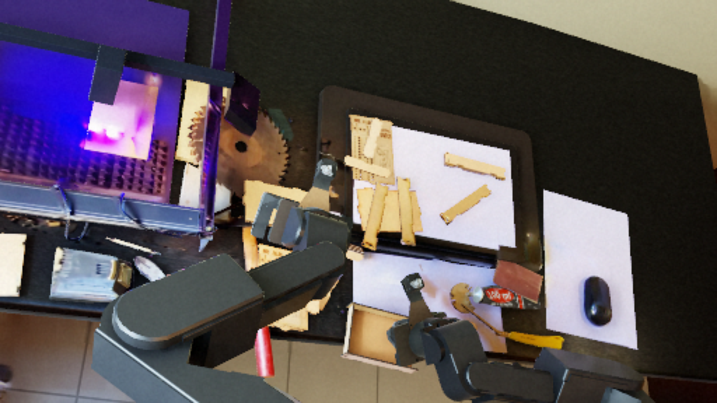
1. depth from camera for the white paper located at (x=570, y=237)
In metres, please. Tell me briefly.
Depth: 1.66 metres.
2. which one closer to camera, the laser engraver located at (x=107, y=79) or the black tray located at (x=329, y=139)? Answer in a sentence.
The laser engraver is closer to the camera.
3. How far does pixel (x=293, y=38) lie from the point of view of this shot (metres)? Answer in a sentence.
It's about 1.59 metres away.
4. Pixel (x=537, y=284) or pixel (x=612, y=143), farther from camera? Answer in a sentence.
Pixel (x=612, y=143) sits farther back.
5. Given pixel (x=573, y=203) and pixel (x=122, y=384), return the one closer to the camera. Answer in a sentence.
The nearer one is pixel (x=122, y=384).
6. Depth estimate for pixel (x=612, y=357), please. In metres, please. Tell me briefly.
Estimated at 1.58 metres.
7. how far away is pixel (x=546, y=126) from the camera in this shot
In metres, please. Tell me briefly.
1.76 metres.
